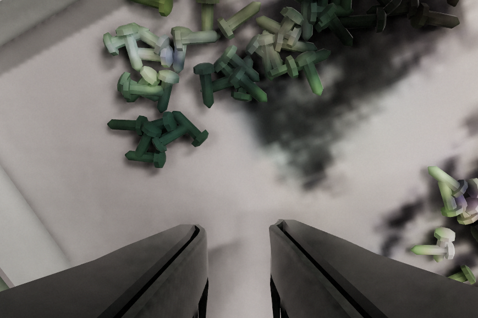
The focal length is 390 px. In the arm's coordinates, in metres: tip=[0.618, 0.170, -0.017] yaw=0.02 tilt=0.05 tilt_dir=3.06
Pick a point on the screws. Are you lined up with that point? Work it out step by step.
Screws: at (243, 69)
Spot straight below the gripper: (246, 214)
Gap right in the image ~ 0.000 m
Gap up in the image ~ 0.036 m
Image right, in the arm's axes = (cos(yaw), sin(yaw)) = (cos(0.02), sin(0.02)) = (1.000, 0.020)
Image up, in the arm's axes = (-sin(yaw), cos(yaw)) = (-0.020, 1.000)
Move = gap right * image right + gap up * image up = 0.000 * (1.000, 0.020) + 0.036 * (-0.020, 1.000) = (-0.001, 0.036) m
Goal = tip + move = (0.618, 0.170) + (-0.001, 0.036) = (0.617, 0.206) m
Distance to move = sqrt((-0.001)**2 + 0.036**2) = 0.036 m
Lined up (within 0.02 m)? 0.036 >= 0.02, so no
